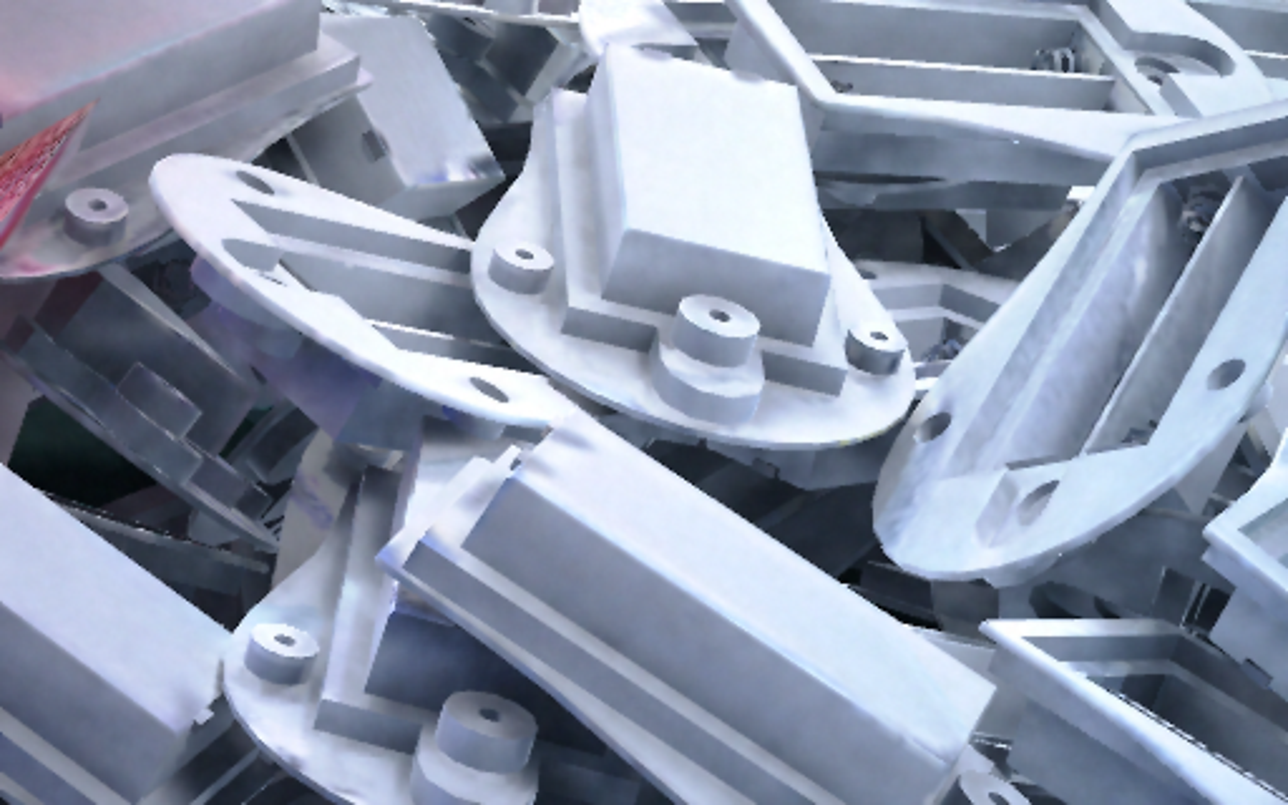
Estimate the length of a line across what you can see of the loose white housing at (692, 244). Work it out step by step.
Physical size ≈ 4.8 cm
Edge pixels: (513, 185), (882, 308)
Size in the image = √((882 - 513)² + (308 - 185)²) = 389 px
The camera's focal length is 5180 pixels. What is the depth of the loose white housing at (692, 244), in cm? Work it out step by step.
Depth = focal length × physical size / size in the image = 5180 × 4.8 / 389 = 63.9 cm
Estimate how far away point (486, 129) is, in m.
0.730
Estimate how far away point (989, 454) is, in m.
0.610
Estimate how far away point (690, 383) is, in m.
0.596
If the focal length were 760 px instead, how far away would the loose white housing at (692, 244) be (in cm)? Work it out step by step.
Depth = focal length × physical size / size in the image = 760 × 4.8 / 389 = 9.4 cm
